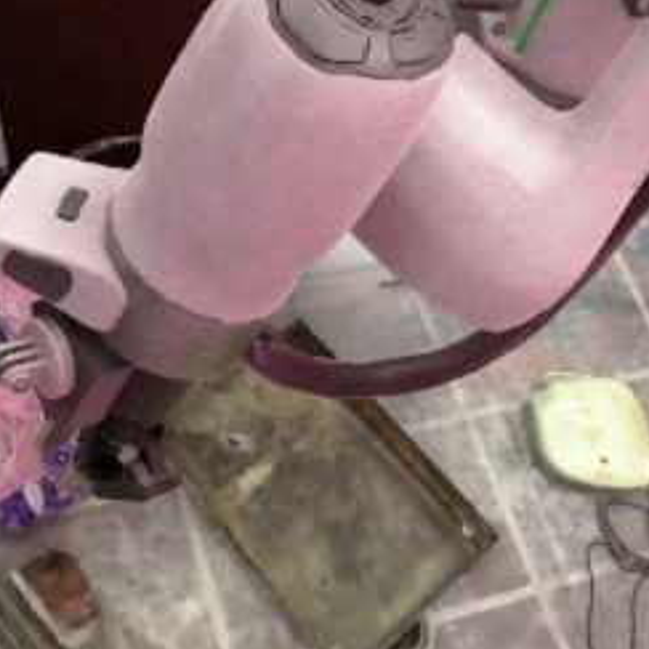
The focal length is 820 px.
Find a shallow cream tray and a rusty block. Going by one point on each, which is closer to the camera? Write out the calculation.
Shallow cream tray: at (597, 448), depth ≈ 65.4 cm
Rusty block: at (81, 639), depth ≈ 51.8 cm
Depths: 51.8 < 65.4
Closer to the camera: rusty block
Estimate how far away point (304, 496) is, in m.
0.600
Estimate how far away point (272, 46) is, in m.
0.253
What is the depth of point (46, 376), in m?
0.381
